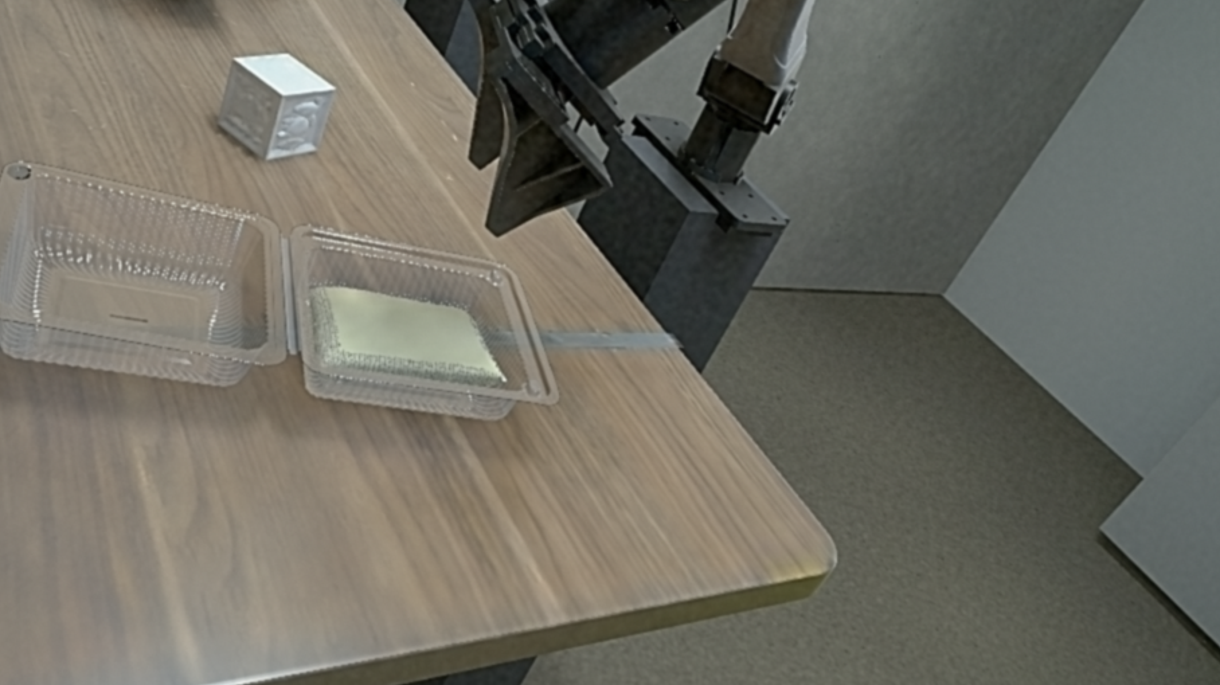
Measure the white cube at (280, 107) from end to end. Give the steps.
Real span ≈ 7.3 cm
Opposite edges: (224, 92), (326, 121)
Span in pixels = √((326 - 224)² + (121 - 92)²) = 106 px
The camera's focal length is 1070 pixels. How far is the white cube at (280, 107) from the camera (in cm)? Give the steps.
Distance from the camera = focal length × real span / span in pixels = 1070 × 7.3 / 106 = 73.7 cm
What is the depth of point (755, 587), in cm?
60.1
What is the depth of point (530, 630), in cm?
51.0
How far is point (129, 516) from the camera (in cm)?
47.1
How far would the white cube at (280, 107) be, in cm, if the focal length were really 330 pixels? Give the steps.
Distance from the camera = focal length × real span / span in pixels = 330 × 7.3 / 106 = 22.7 cm
